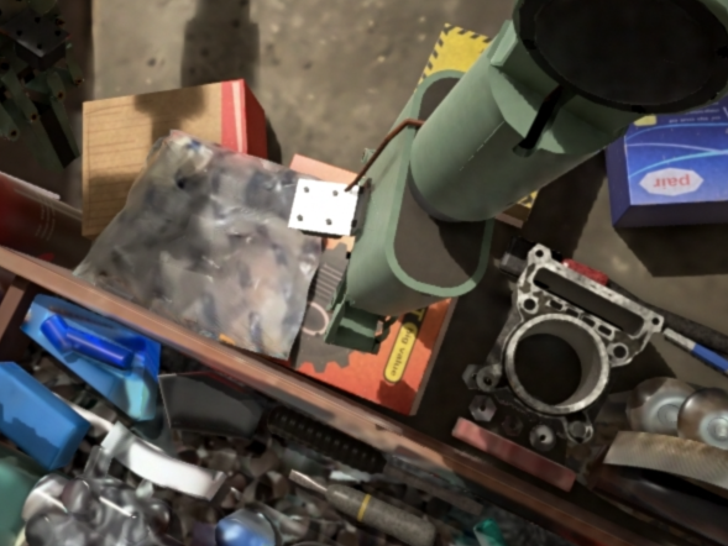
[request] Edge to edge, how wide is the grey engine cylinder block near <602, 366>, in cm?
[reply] 8.9 centimetres
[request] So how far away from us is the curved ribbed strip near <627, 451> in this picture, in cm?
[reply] 55.5 centimetres
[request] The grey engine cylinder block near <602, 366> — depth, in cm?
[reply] 53.7 centimetres
